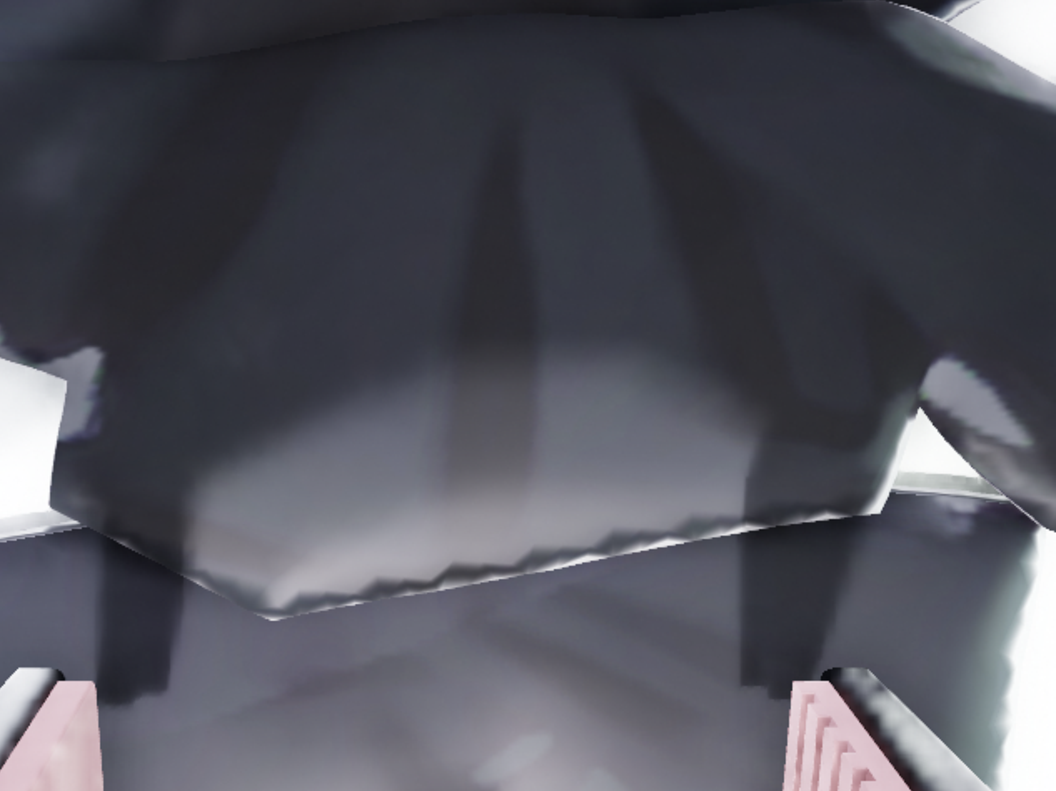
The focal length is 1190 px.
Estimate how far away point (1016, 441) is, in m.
0.13
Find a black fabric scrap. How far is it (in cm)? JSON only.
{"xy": [673, 266], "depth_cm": 12.3}
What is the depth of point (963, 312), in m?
0.13
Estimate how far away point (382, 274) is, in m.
0.12
